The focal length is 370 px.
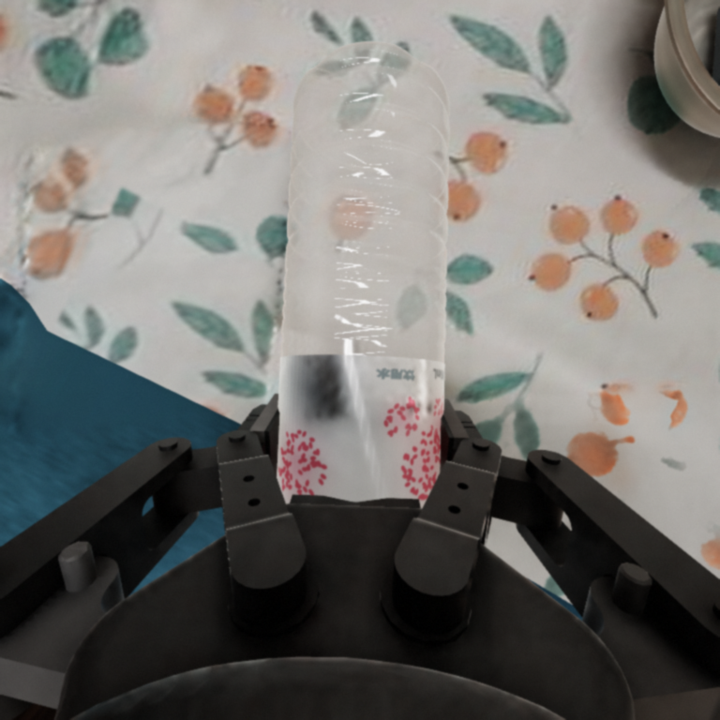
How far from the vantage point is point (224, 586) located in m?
0.064

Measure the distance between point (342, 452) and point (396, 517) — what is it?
0.036 meters

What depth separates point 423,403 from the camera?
12.3cm

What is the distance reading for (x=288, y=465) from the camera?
0.408 feet

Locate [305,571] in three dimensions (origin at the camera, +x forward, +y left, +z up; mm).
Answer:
(60, 9, -34)

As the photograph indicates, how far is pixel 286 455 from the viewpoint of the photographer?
0.413 ft

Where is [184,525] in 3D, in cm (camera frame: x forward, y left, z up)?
(10.7, 5.1, -4.8)

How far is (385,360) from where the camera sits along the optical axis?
117mm

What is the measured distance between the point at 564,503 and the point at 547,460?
15 millimetres

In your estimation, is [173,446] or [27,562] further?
[173,446]

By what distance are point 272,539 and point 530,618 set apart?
0.044m

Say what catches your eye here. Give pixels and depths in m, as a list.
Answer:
- clear plastic water bottle (367,240): 0.119 m

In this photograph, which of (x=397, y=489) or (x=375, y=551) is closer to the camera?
(x=375, y=551)

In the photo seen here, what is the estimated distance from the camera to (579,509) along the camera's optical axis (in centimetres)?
8.5

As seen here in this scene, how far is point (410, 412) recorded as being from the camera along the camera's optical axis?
11.9 cm

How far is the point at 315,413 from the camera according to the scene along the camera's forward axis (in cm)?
11.9

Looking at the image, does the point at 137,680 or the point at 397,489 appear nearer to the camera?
the point at 137,680

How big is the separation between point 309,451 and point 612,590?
0.082m
